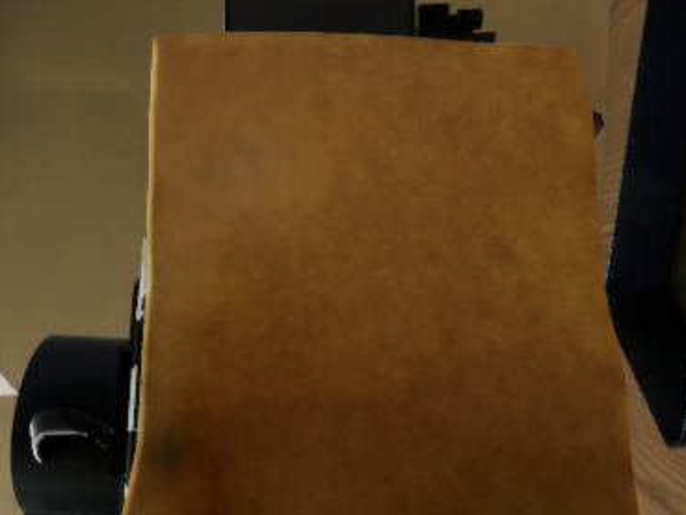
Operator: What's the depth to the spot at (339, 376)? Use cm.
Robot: 9.9
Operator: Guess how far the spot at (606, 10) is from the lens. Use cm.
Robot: 85.8
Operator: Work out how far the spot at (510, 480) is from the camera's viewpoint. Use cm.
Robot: 9.6
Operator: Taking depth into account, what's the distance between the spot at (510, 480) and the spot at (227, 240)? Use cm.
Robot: 4.1
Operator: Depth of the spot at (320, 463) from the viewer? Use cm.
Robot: 9.7
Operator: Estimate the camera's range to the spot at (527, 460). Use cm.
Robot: 9.7
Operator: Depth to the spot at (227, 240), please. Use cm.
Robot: 10.8
